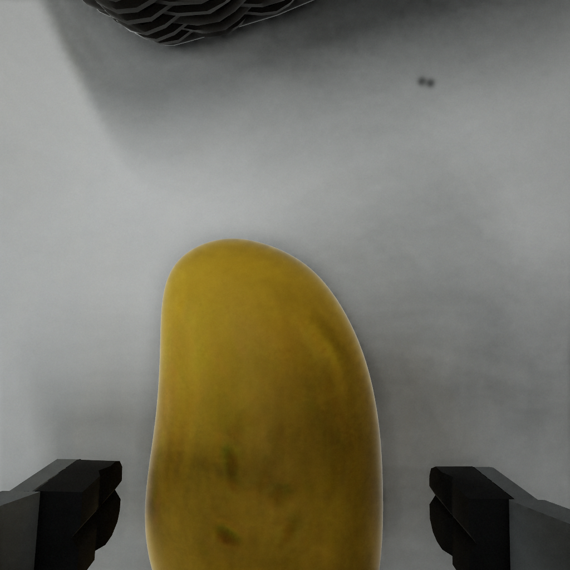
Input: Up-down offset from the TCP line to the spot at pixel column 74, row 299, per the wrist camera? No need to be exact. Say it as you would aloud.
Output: Up: five centimetres
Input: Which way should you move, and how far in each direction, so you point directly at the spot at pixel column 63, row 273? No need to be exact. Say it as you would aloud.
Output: Left: seven centimetres and up: six centimetres
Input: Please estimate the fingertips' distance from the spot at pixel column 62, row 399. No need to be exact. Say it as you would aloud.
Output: Eight centimetres
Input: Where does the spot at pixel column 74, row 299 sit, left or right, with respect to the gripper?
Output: Left
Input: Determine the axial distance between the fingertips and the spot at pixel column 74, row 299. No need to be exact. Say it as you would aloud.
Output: Three centimetres
